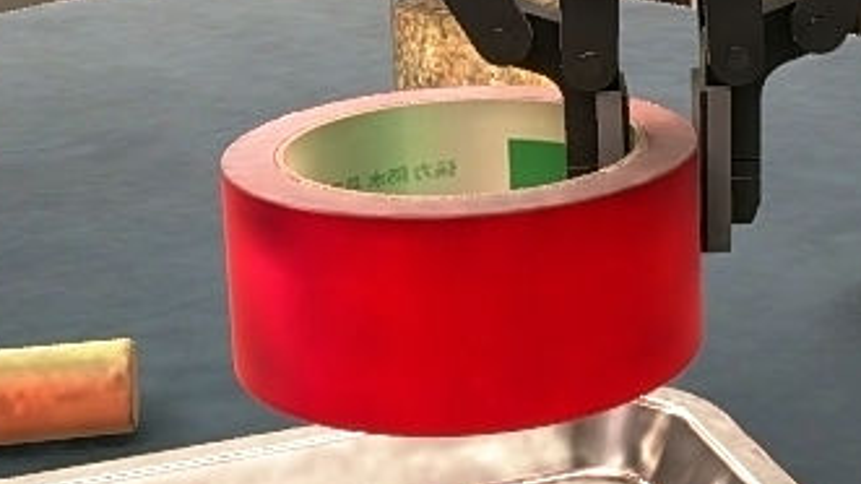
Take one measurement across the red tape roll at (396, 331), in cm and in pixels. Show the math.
Actual size ~ 9.8 cm
Edges: (226, 267), (702, 256)
Size in pixels = sqrt((702 - 226)**2 + (267 - 256)**2) = 476 px
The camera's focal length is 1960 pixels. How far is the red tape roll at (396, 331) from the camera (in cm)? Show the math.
Depth = focal length * actual size / size in pixels = 1960 * 9.8 / 476 = 40.4 cm
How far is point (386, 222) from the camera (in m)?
0.377
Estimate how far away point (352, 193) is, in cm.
39.1
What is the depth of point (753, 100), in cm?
42.3
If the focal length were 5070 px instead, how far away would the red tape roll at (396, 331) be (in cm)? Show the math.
Depth = focal length * actual size / size in pixels = 5070 * 9.8 / 476 = 104.4 cm
